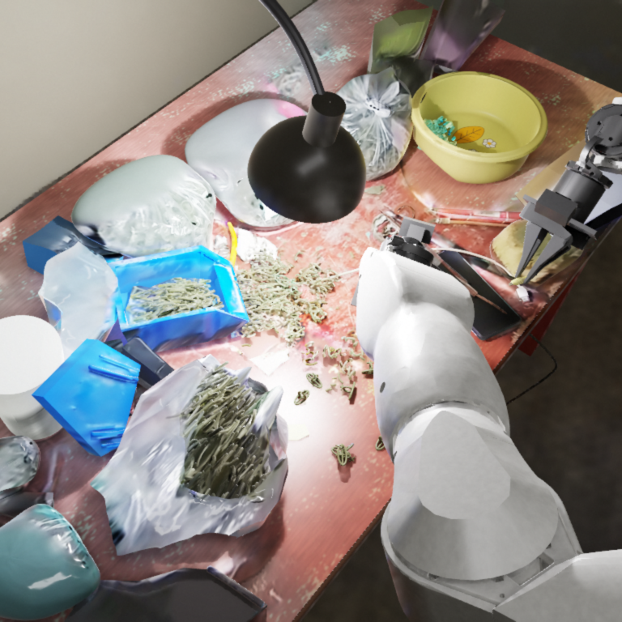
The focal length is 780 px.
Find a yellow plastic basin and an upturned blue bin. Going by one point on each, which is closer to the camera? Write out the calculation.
Yellow plastic basin: at (490, 141), depth ≈ 140.6 cm
Upturned blue bin: at (104, 389), depth ≈ 100.4 cm
Depths: 100.4 < 140.6
Closer to the camera: upturned blue bin
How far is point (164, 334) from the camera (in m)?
1.108
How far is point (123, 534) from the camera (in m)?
0.934
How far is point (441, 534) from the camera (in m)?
0.474
